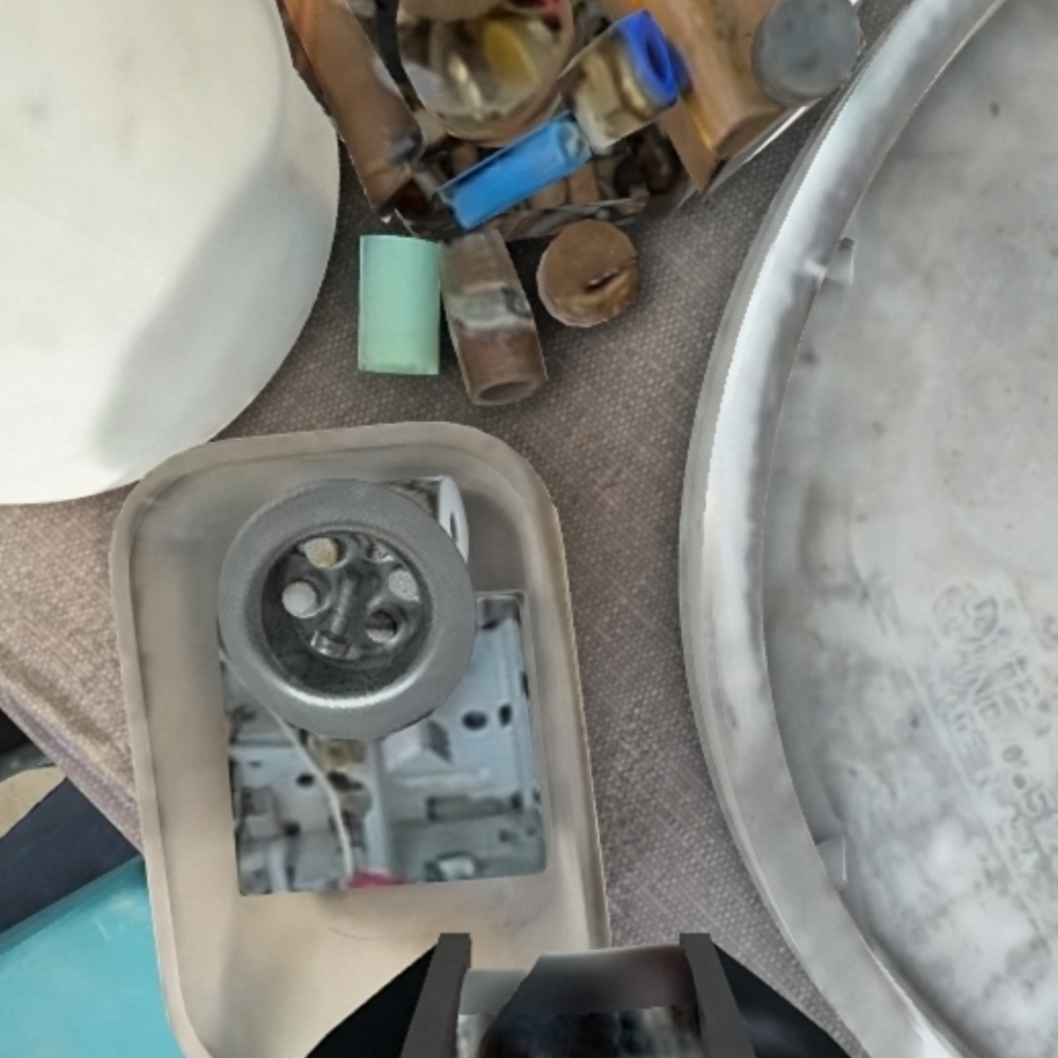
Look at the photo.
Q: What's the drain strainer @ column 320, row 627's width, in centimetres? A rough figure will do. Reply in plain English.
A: The true width of the drain strainer @ column 320, row 627 is 7 cm.
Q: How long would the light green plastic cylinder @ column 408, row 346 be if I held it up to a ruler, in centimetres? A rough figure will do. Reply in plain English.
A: End to end, the light green plastic cylinder @ column 408, row 346 spans about 3 cm.
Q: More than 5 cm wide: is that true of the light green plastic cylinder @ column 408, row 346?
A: no
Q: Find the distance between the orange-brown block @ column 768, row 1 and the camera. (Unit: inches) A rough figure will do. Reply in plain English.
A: The camera sees the orange-brown block @ column 768, row 1 at a depth of 6 in.
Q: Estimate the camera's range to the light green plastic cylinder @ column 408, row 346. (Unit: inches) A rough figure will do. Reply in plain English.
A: Along the camera's viewing axis, the light green plastic cylinder @ column 408, row 346 is 7 in out.
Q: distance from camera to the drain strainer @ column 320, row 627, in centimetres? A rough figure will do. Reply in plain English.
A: The z-distance from the camera to the drain strainer @ column 320, row 627 is 17 cm.
